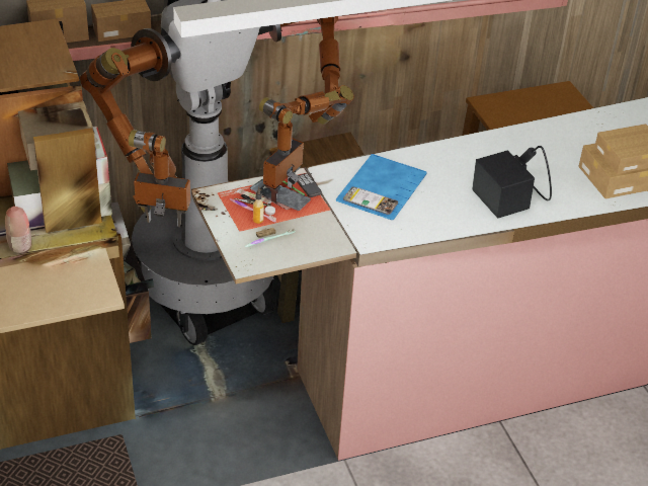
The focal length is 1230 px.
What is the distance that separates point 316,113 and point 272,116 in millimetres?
321

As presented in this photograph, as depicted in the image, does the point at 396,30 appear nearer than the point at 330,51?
No

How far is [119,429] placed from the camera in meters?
4.327

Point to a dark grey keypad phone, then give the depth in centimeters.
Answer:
(306, 182), 389.1 centimeters

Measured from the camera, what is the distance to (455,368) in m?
4.160

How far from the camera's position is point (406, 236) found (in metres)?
3.739

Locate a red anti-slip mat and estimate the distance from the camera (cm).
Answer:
(280, 214), 378.7 cm

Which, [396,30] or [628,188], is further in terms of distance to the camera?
[396,30]

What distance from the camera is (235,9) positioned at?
247.4 cm

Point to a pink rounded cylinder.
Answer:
(15, 221)

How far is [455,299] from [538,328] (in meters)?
0.408

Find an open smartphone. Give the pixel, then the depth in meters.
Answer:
(369, 198), 3.850 meters

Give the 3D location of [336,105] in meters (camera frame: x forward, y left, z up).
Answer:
(3.912, -0.040, 0.437)

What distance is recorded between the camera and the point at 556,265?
157.37 inches

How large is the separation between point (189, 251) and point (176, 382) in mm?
482

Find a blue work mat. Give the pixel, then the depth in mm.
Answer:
(397, 188), 3909 mm

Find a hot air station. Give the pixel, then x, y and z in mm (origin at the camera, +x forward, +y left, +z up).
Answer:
(505,176), at (3781, -559, 204)

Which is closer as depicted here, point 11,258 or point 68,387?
point 11,258

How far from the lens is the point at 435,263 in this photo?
12.452 feet

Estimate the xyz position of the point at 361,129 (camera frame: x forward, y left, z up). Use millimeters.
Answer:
(5201, -161, 482)

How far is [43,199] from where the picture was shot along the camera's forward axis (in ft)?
12.156

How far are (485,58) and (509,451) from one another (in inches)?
69.26

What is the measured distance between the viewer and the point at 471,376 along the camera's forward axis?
13.843ft
